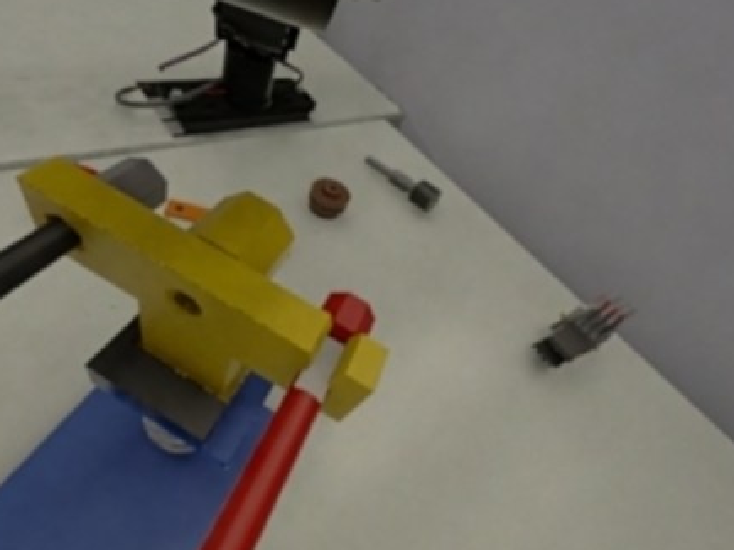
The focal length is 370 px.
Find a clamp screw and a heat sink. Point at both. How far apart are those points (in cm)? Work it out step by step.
Clamp screw: at (426, 189), depth ≈ 45.8 cm
Heat sink: at (574, 336), depth ≈ 34.1 cm
Difference across the image ≈ 18.7 cm
Depth difference = 45.8 - 34.1 = 11.7 cm
Straight-line distance = sqrt(difference across the image^2 + depth difference^2) = sqrt(18.7^2 + 11.7^2) = 22.1 cm
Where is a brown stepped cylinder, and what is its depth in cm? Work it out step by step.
Position in the image: (329, 193)
Edge pixels: (318, 217), (337, 180)
Span in the image = sqrt((337 - 318)^2 + (217 - 180)^2) = 42 px
Actual span ≈ 4.6 cm
Depth = focal length * actual span / span in the image = 370 * 4.6 / 42 = 40.5 cm
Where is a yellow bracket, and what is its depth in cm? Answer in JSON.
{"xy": [230, 321], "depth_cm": 11.9}
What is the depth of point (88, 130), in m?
0.384
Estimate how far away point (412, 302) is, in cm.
37.8
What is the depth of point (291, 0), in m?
0.094
